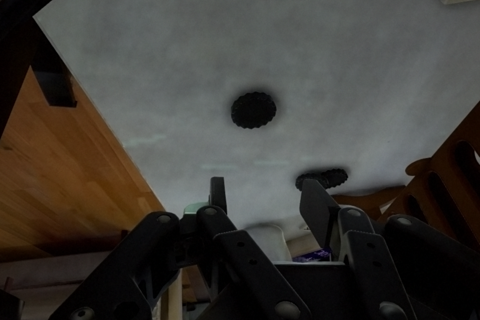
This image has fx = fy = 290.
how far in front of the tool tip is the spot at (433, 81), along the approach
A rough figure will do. 5 cm
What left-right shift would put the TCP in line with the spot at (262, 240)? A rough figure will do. right by 4 cm
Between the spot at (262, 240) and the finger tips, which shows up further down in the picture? the spot at (262, 240)
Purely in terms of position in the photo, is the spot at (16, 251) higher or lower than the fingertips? lower
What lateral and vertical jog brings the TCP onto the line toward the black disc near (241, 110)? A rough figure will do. left by 1 cm, up by 4 cm
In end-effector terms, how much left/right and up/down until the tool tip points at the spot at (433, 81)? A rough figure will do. right by 13 cm, up by 6 cm
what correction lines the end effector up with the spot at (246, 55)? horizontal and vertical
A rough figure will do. left by 1 cm, up by 8 cm
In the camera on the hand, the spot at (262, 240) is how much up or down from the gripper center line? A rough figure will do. down by 15 cm
